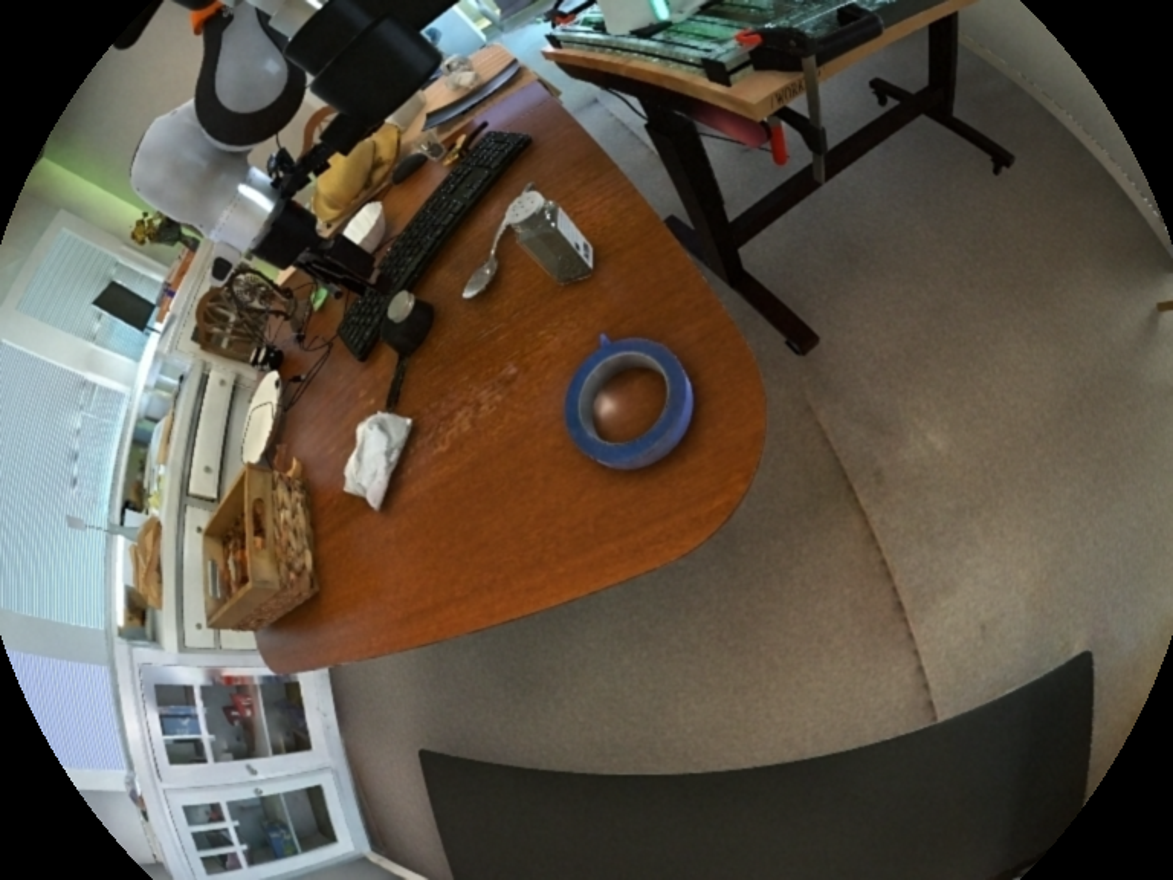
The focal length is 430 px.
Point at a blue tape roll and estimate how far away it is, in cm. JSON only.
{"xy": [648, 446], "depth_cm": 32.0}
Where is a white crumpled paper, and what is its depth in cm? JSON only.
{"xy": [362, 466], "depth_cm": 44.5}
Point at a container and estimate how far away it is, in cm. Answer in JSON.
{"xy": [552, 229], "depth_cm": 35.5}
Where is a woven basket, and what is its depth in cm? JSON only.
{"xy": [268, 515], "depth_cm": 50.1}
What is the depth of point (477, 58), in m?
0.898
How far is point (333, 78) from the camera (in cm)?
6.8
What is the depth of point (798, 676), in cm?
83.0
